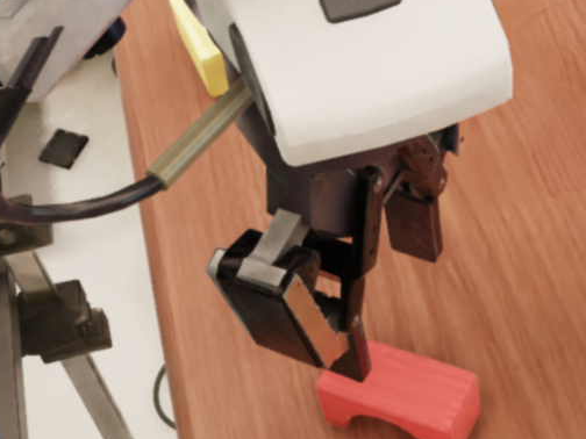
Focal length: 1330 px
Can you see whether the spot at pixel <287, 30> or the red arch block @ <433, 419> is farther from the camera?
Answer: red arch block @ <433, 419>
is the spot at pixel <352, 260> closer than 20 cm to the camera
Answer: No
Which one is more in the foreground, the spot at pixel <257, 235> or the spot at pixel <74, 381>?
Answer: spot at pixel <257, 235>
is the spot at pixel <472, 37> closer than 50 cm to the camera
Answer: Yes
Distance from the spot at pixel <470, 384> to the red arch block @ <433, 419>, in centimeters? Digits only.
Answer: 2.2
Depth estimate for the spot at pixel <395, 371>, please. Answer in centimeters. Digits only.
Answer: 54.8
